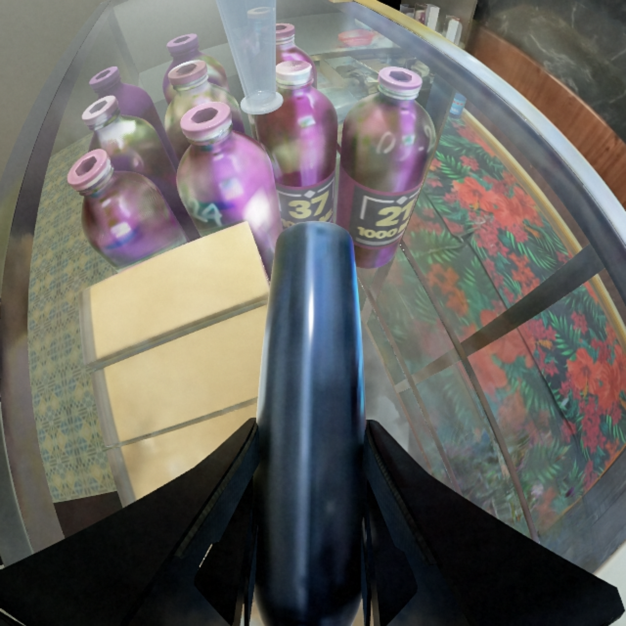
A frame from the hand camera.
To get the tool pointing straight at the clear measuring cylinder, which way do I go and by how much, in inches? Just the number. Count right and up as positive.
-1.2, 6.2
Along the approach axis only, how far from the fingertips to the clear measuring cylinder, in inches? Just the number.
3.2
